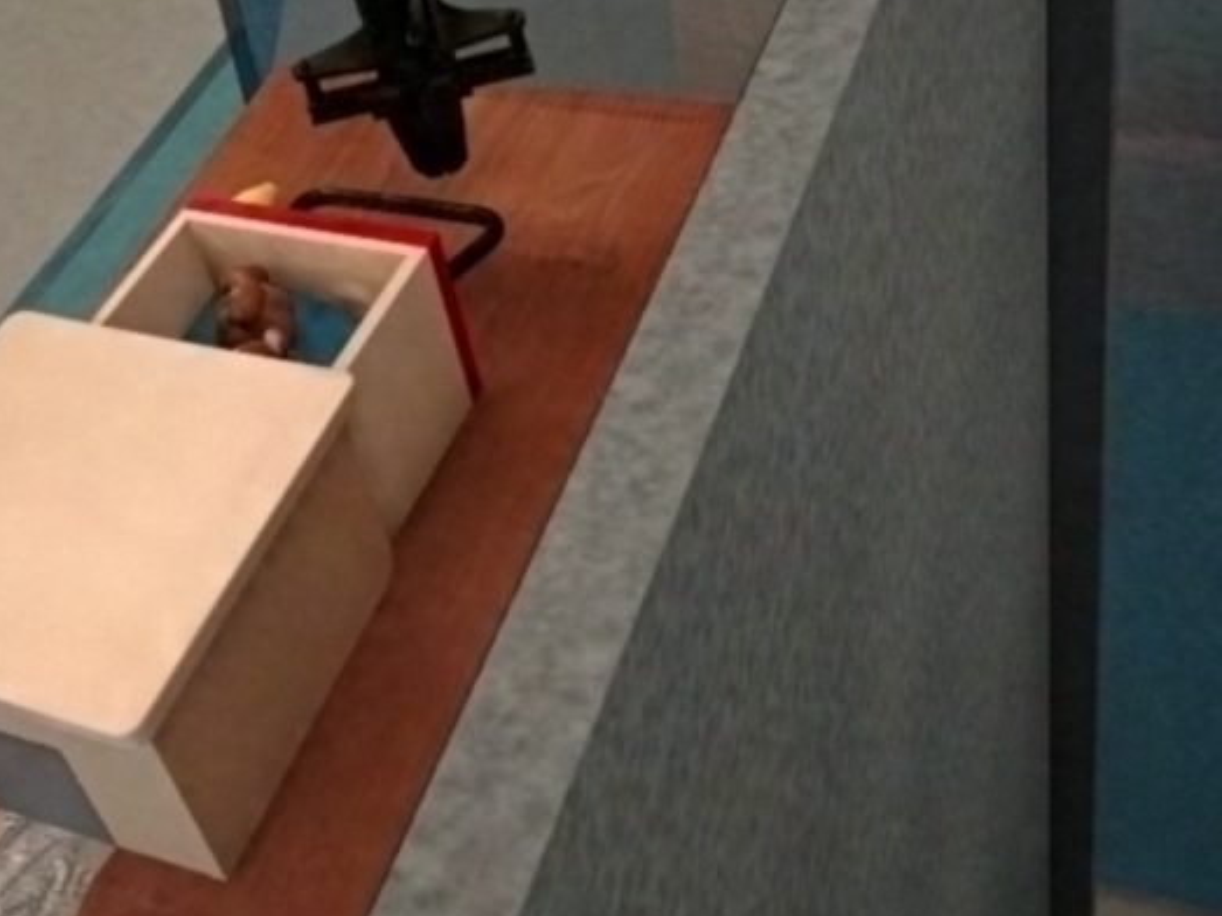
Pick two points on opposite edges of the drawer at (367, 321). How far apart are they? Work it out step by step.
Actual size ≈ 14.1 cm
Endpoints: (196, 196), (474, 400)
Size in pixels = √((474 − 196)² + (400 − 196)²) = 345 px
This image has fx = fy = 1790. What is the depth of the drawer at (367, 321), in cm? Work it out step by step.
Depth = focal length × actual size / size in pixels = 1790 × 14.1 / 345 = 73.2 cm
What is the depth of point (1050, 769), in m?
0.896
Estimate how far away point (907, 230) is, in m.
0.427
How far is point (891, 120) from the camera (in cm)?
39.8
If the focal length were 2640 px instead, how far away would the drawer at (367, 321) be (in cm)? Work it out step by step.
Depth = focal length × actual size / size in pixels = 2640 × 14.1 / 345 = 107.9 cm
